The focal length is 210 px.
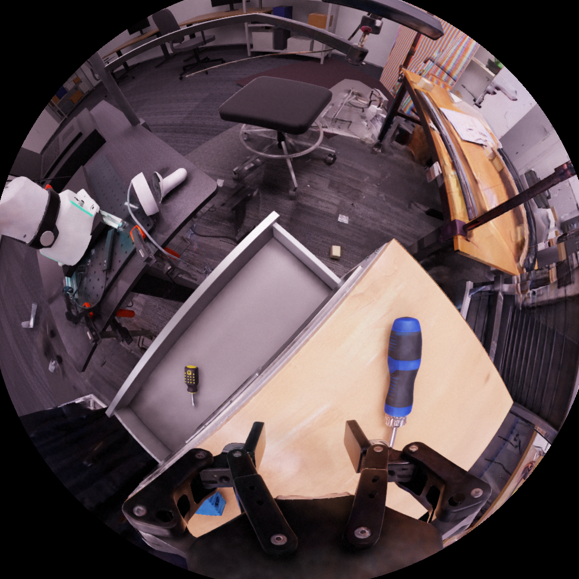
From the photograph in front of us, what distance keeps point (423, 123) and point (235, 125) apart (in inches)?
54.36

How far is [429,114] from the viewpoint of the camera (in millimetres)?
482

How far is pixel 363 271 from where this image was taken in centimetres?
25.8

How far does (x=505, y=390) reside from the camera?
0.21 metres

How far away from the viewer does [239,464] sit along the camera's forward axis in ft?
0.24

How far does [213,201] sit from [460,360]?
1367 mm

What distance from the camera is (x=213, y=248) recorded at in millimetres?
1139

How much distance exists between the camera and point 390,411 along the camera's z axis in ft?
0.62

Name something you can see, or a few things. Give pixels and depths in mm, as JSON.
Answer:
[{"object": "stool", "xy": [297, 103], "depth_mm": 697}, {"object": "hand controller", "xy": [170, 182], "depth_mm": 349}, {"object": "blue grey screwdriver", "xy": [399, 370], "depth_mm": 189}, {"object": "small hub", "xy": [108, 253], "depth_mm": 333}]

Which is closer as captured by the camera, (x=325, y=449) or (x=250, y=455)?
(x=250, y=455)

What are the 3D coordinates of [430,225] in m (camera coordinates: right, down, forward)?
(0.988, -0.446, 1.194)

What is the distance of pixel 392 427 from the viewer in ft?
0.64

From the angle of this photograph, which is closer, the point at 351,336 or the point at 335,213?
the point at 351,336

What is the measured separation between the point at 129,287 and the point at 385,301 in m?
0.46

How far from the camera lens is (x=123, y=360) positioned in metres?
1.03

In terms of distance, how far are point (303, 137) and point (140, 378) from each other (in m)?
1.66

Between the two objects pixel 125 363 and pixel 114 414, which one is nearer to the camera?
pixel 114 414

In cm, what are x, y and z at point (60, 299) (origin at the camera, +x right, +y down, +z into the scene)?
(-64.7, 3.5, 33.8)
